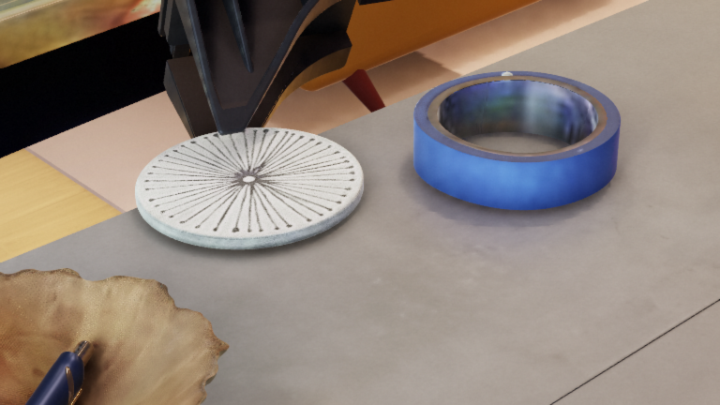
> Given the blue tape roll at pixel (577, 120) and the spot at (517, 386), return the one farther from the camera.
The blue tape roll at pixel (577, 120) is more distant.
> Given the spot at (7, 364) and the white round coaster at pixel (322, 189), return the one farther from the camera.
The white round coaster at pixel (322, 189) is more distant.
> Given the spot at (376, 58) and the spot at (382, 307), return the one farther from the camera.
The spot at (376, 58) is more distant.
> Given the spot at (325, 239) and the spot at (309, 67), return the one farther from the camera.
The spot at (309, 67) is more distant.
